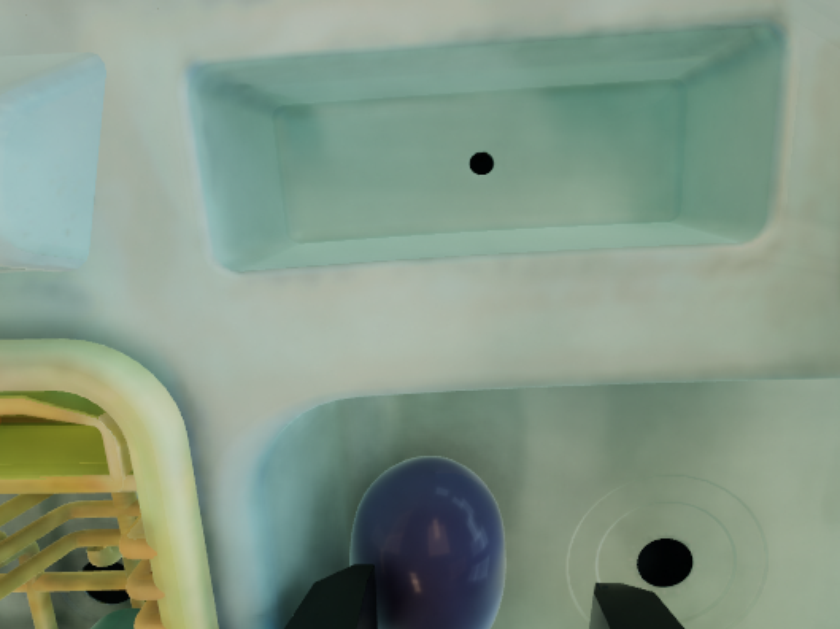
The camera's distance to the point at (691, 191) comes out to 12 cm.
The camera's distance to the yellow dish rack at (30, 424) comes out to 13 cm.
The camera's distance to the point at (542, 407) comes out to 16 cm.
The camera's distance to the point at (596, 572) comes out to 17 cm.
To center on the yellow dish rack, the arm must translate left.
